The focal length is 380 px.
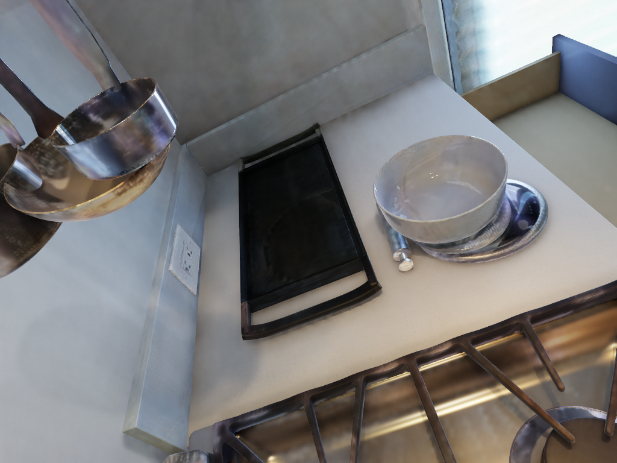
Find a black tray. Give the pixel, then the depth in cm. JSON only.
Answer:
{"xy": [291, 211], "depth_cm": 73.6}

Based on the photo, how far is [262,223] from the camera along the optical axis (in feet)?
2.442

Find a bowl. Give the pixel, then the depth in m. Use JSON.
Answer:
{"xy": [447, 190], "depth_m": 0.592}

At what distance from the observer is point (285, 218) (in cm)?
72.8

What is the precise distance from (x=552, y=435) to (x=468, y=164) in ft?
1.198

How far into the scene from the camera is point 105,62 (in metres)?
0.178

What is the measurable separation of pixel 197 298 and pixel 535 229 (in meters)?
0.558

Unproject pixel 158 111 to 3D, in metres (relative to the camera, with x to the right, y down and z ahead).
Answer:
(-0.063, -0.050, 0.161)

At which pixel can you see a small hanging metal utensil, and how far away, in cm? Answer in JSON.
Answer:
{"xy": [103, 133], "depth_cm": 14.7}

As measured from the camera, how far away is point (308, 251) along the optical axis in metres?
0.644

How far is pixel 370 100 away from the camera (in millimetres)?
948

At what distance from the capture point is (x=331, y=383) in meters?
0.451

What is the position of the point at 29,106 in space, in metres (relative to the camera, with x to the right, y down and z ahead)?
(-0.144, -0.065, 0.197)

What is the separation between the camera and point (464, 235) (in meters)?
0.489

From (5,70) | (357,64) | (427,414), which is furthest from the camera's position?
(357,64)

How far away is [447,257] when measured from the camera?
1.784 feet

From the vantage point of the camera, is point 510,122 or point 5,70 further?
point 510,122

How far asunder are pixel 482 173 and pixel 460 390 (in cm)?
30.4

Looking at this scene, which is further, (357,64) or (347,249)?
(357,64)

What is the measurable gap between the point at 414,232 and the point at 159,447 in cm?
43.0
